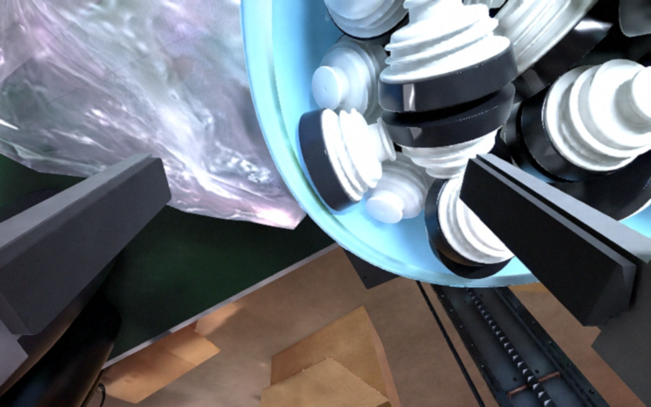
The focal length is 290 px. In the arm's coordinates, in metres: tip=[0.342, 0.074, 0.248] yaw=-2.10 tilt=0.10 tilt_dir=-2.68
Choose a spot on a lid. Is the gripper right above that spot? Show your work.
Lid: at (333, 167)
Going straight down, the gripper lands at: (298, 85)
Gap right in the picture ~ 0.018 m
Gap up in the picture ~ -0.039 m
Picture right, in the arm's axes = (cos(yaw), sin(yaw)) = (cos(-2.10), sin(-2.10)) = (-0.505, -0.863)
Picture up, in the arm's axes = (-sin(yaw), cos(yaw)) = (0.863, -0.505)
Move = gap right * picture right + gap up * picture up = 0.018 * (-0.505, -0.863) + (-0.039) * (0.863, -0.505) = (-0.043, 0.004) m
Target = tip + move = (0.342, 0.074) + (-0.043, 0.004) = (0.299, 0.078) m
Length of the move = sqrt((-0.043)**2 + 0.004**2) = 0.043 m
Lined up (within 0.02 m)? 0.043 >= 0.02, so no
